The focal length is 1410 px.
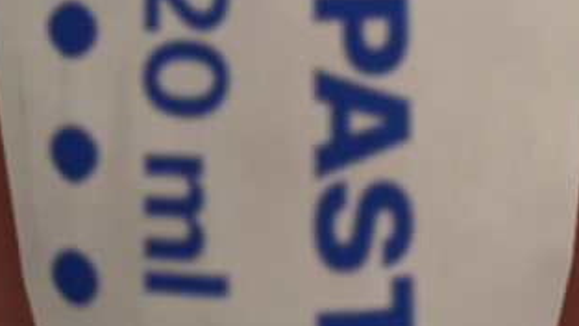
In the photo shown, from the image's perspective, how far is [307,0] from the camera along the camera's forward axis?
9.6cm

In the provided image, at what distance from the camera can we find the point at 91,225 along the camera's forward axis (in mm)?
98

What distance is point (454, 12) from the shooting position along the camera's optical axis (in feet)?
0.32

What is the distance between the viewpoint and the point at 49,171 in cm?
10.0

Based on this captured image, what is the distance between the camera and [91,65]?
0.10 metres

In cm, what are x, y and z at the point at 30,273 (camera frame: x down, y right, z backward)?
(0.8, -1.8, -10.2)

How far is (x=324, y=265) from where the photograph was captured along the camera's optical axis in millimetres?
94

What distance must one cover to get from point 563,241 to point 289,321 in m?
0.02

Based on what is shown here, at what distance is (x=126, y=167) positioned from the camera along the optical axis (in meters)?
0.10

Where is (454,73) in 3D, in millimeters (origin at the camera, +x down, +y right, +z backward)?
(-6, 11, -96)

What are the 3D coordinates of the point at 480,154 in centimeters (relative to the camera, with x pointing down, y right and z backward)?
(-0.1, 1.3, -9.6)

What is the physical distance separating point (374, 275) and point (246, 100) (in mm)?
15

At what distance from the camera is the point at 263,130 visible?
9.5 cm

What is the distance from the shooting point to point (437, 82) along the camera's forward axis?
3.76 inches

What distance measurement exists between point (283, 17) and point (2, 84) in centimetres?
2.1
